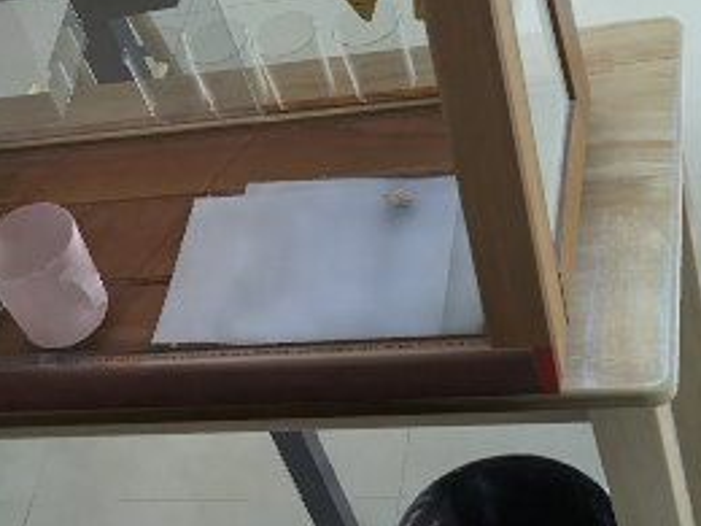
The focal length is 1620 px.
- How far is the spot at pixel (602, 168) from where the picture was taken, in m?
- 1.28 meters
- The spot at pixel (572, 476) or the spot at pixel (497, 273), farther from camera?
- the spot at pixel (572, 476)
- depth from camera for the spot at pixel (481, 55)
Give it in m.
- 1.02 meters
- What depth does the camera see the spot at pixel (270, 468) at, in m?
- 2.46 meters
